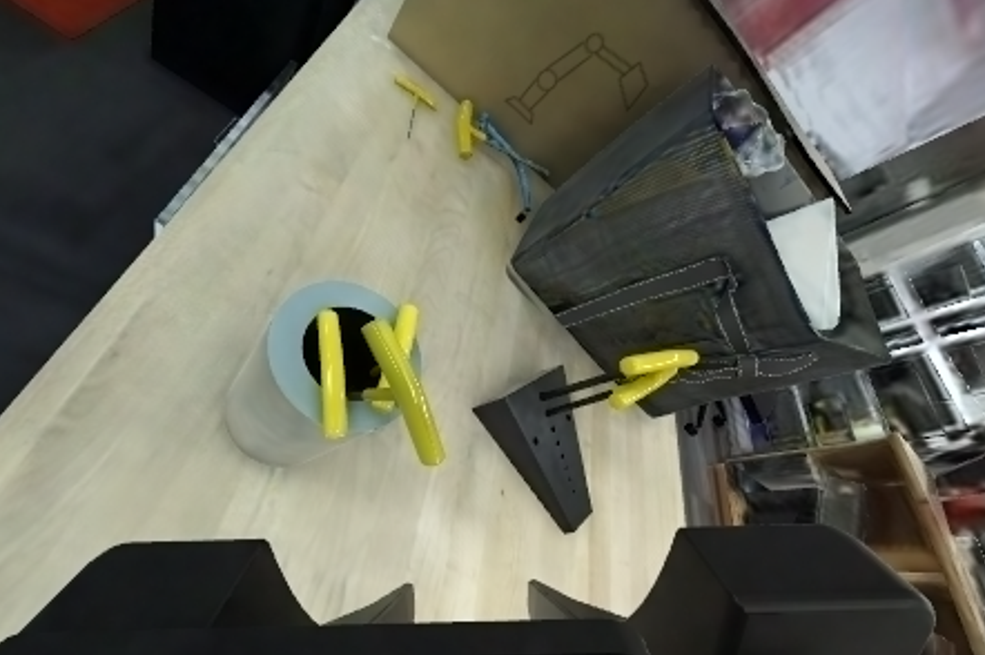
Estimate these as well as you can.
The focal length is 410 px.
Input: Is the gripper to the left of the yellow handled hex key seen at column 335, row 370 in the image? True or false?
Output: False.
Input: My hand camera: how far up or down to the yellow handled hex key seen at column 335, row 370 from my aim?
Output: Up by 0.036 m.
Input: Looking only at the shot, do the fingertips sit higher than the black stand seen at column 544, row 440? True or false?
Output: False.
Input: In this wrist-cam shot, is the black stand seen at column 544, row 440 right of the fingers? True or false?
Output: True.
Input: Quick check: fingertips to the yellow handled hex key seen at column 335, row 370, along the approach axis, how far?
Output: 0.110 m.
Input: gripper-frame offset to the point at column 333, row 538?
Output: Left by 0.113 m, then down by 0.151 m, then forward by 0.175 m.
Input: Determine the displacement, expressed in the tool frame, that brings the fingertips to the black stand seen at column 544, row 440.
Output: Right by 0.102 m, then down by 0.152 m, then forward by 0.329 m.
